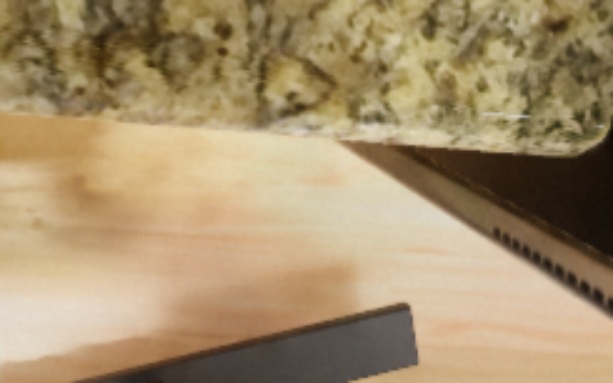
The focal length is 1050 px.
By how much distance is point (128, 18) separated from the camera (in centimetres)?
39.7

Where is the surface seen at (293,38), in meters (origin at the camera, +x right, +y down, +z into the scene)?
(-0.005, -0.060, 0.413)

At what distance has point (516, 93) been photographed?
1.441 ft

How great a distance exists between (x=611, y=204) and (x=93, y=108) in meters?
0.23

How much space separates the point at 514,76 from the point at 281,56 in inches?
3.88

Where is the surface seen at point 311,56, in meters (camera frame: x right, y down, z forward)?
(0.002, -0.054, 0.416)

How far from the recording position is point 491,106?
438mm

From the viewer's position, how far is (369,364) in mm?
1278

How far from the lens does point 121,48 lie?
39.9cm

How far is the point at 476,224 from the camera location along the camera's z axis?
0.61m

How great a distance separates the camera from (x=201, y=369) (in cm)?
123.0

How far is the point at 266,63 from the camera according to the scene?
413mm

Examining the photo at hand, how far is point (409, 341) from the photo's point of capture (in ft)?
4.21

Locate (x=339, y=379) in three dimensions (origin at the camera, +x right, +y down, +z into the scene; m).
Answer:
(0.039, 0.228, 1.274)
